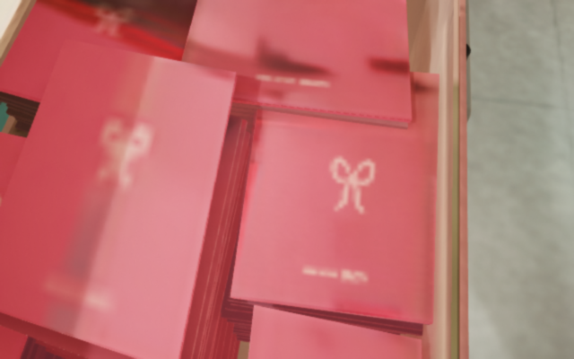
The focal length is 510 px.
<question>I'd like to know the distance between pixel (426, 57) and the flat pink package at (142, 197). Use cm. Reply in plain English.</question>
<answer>From pixel (426, 57) to the flat pink package at (142, 197) it is 24.8 cm.</answer>
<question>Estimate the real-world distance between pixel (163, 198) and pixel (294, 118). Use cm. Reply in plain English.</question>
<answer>Between pixel (163, 198) and pixel (294, 118), the distance is 9.9 cm.</answer>
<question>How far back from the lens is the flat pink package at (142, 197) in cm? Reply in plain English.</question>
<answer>Seen from the camera, the flat pink package at (142, 197) lies at a depth of 26.2 cm.</answer>
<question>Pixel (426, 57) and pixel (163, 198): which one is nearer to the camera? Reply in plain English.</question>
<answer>Comparing how far pixel (426, 57) and pixel (163, 198) are from the camera, the nearer is pixel (163, 198).</answer>
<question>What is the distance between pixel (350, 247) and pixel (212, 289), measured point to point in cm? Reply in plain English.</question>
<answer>From pixel (350, 247) to pixel (212, 289) it is 7.6 cm.</answer>
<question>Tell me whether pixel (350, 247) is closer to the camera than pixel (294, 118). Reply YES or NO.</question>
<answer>YES</answer>
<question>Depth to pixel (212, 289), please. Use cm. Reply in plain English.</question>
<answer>The camera is separated from pixel (212, 289) by 25.9 cm.</answer>
